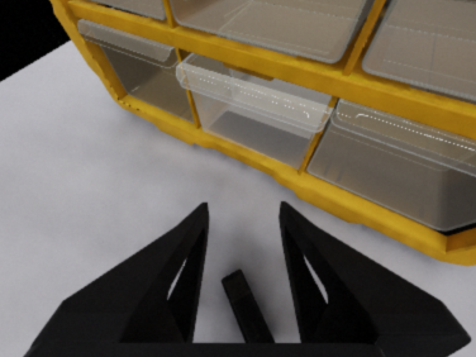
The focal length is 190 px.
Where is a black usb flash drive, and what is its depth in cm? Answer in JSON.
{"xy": [237, 282], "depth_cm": 14.4}
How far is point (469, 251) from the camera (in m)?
0.13
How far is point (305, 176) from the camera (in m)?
0.18
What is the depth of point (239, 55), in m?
0.12
